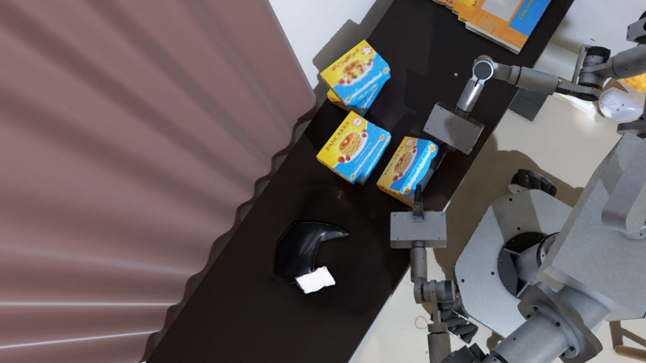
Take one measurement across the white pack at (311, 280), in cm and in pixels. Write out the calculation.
Physical span ≈ 9.5 cm
Opposite edges: (298, 286), (330, 274)
Apparent span = √((330 - 298)² + (286 - 274)²) = 34 px
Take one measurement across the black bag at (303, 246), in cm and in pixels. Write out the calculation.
Physical span ≈ 20.5 cm
Opposite edges: (276, 274), (326, 224)
Apparent span = √((326 - 276)² + (274 - 224)²) = 71 px
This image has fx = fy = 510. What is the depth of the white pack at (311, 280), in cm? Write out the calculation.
Depth = focal length × physical span / apparent span = 510 × 9.5 / 34 = 142.5 cm
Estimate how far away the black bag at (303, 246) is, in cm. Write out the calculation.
Depth = focal length × physical span / apparent span = 510 × 20.5 / 71 = 147.3 cm
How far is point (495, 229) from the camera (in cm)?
185.4
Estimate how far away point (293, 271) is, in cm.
147.4
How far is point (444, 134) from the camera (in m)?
1.40
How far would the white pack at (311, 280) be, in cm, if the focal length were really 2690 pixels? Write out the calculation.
Depth = focal length × physical span / apparent span = 2690 × 9.5 / 34 = 751.6 cm
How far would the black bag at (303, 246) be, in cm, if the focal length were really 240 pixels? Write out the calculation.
Depth = focal length × physical span / apparent span = 240 × 20.5 / 71 = 69.3 cm
